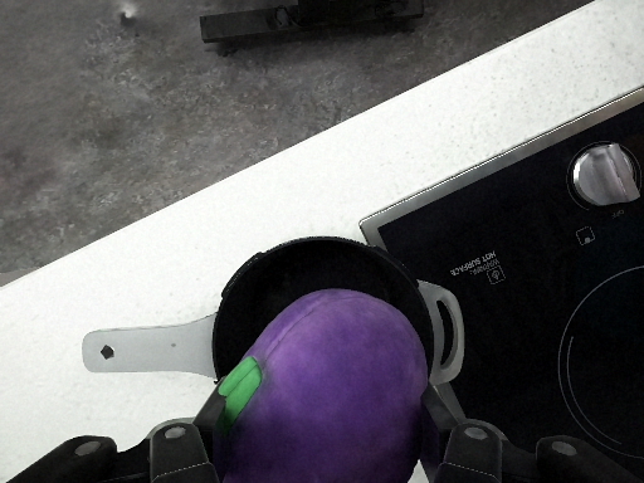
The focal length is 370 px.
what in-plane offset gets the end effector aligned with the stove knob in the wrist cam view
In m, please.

right by 0.187 / up by 0.094

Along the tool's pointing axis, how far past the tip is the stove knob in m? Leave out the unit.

0.116

